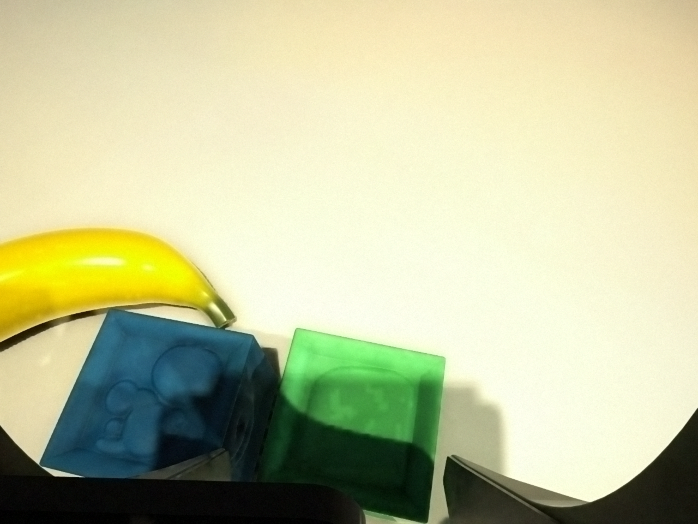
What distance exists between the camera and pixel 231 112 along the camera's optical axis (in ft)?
0.969

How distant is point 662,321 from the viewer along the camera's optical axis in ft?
0.818

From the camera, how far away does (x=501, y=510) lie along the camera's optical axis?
0.106 meters

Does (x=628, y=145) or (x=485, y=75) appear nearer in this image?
(x=628, y=145)

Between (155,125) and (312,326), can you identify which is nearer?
(312,326)

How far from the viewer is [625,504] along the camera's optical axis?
65 millimetres

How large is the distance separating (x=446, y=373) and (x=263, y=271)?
99 mm

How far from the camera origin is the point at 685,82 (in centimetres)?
32.5

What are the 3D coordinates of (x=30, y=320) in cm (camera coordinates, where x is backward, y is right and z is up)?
(-21.6, -13.3, -2.5)

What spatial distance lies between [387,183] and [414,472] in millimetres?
158

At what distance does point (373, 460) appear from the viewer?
0.165 meters

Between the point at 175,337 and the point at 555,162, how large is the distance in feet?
0.738

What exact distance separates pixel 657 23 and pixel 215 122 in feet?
0.992

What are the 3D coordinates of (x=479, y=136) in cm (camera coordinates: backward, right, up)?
(-29.7, 7.5, 7.2)

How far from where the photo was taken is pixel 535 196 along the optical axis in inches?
10.99

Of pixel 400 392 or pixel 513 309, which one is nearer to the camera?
pixel 400 392

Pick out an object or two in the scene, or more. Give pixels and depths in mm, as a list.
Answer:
- toy banana (34,278): 207 mm
- green block (338,433): 169 mm

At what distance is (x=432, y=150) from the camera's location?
290 mm
